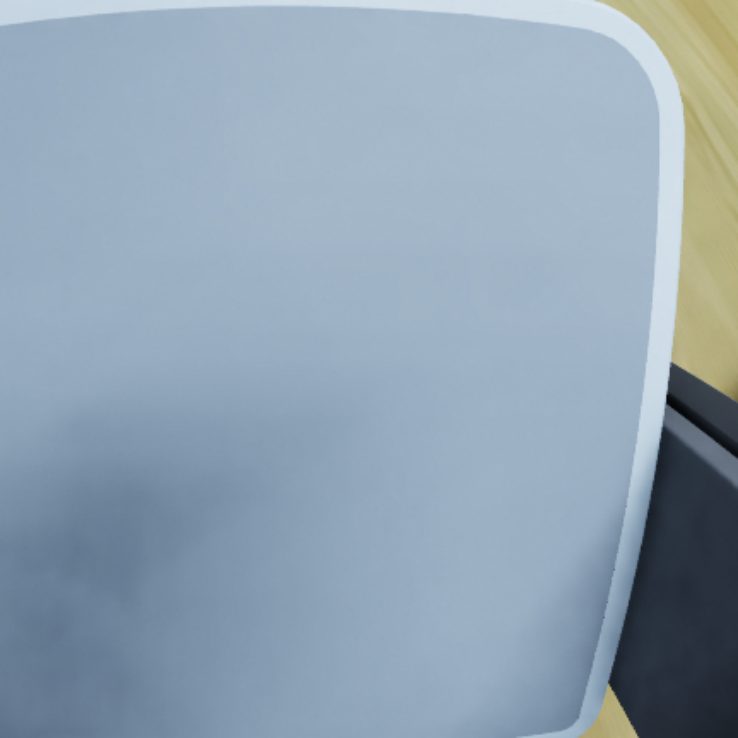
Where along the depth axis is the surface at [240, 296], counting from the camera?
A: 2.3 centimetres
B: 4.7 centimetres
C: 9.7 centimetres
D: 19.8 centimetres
B
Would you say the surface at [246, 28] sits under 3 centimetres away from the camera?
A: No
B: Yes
A
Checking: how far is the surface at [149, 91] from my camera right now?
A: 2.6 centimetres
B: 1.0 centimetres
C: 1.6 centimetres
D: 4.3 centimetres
D
